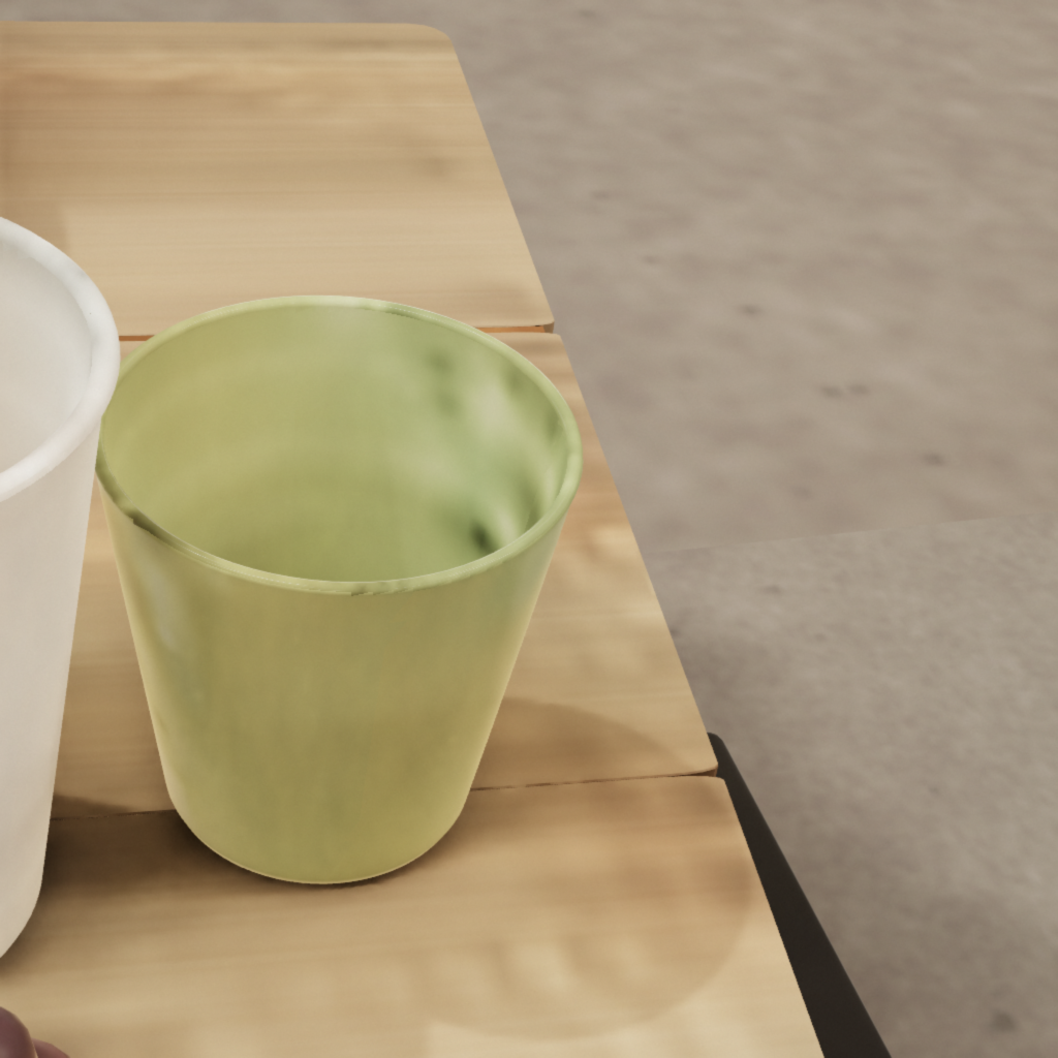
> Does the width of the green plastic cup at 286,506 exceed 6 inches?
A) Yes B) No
B) No
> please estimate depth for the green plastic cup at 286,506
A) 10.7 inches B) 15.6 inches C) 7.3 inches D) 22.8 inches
B) 15.6 inches
